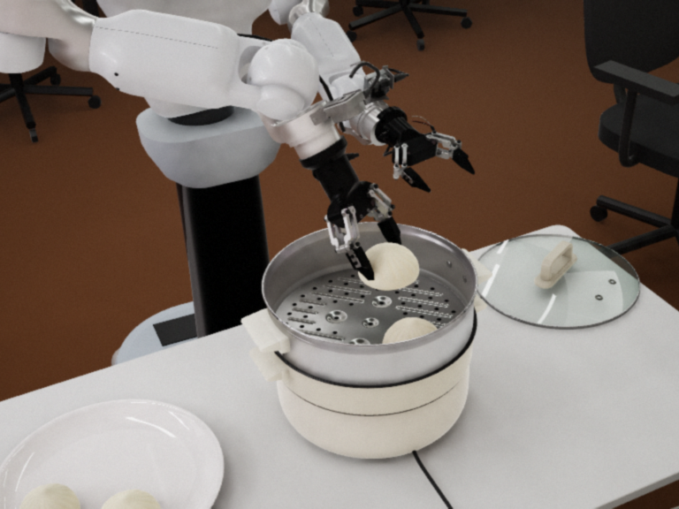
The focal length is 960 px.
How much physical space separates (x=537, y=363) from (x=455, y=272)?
22.0 centimetres

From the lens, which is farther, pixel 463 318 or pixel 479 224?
pixel 479 224

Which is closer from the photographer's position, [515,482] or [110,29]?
[110,29]

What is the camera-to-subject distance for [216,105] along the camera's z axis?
1257mm

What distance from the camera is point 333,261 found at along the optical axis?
4.871 ft

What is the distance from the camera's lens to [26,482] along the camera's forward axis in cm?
132.7

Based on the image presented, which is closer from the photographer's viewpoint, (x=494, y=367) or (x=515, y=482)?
(x=515, y=482)

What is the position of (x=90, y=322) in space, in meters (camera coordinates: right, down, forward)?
(-0.750, 0.206, 2.891)

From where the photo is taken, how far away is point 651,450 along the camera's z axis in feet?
4.40

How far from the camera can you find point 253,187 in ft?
5.91

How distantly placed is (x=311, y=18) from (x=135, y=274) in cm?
145.4

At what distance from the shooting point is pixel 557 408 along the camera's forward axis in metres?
1.42

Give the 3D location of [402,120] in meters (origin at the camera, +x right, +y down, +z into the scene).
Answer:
(0.110, -0.233, 1.675)

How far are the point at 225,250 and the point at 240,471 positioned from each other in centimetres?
58.2

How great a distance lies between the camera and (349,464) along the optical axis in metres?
1.34

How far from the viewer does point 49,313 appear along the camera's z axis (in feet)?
9.65

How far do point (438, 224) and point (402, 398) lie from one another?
80.33 inches
